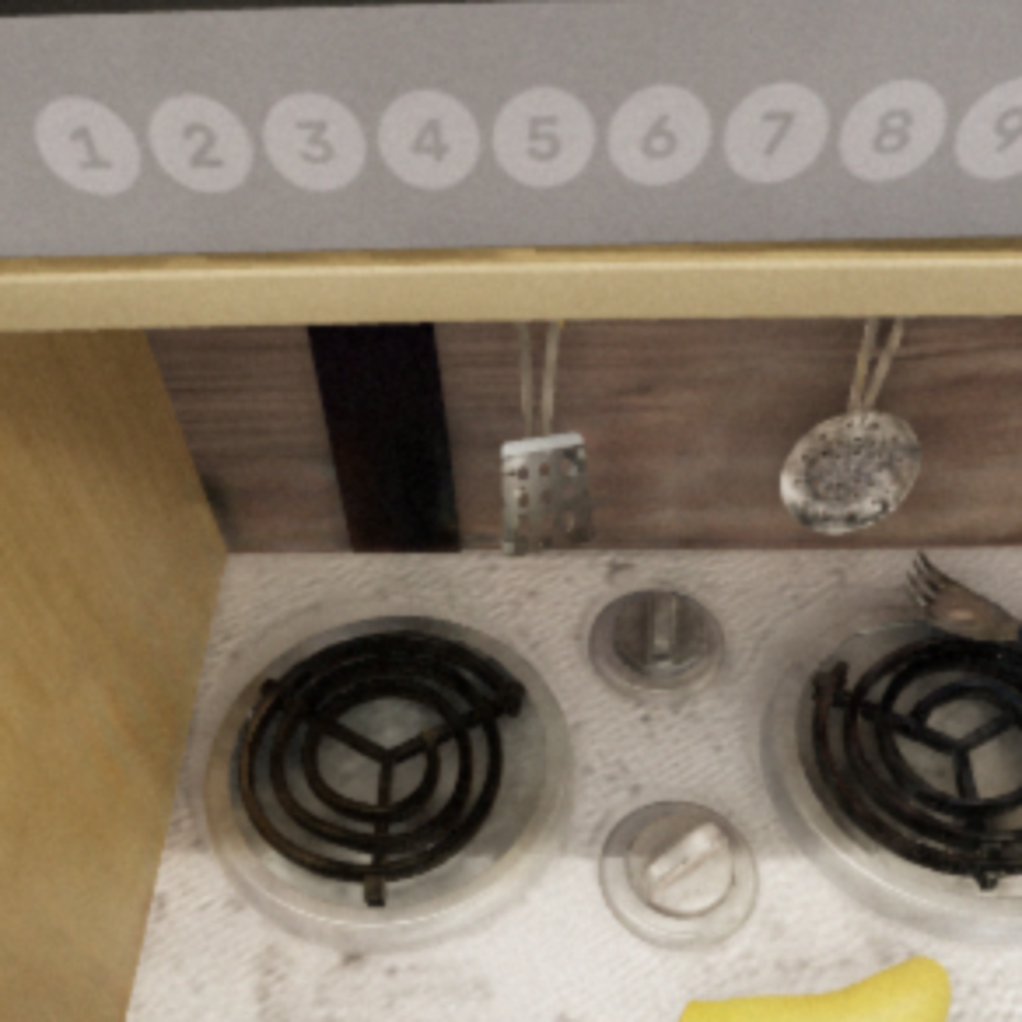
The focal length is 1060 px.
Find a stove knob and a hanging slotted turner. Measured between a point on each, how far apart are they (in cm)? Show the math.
Stove knob: pixel (684, 883), depth ≈ 34.7 cm
Hanging slotted turner: pixel (561, 533), depth ≈ 37.3 cm
Offset across the image ≈ 12.3 cm
Depth offset = 37.3 - 34.7 = 2.6 cm
Distance = √(offset across the image² + depth offset²) = √(12.3² + 2.6²) = 12.6 cm
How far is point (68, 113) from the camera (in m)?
0.147
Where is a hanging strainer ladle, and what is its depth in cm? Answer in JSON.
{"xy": [838, 425], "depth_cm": 35.5}
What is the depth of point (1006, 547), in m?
0.443
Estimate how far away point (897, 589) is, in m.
0.432
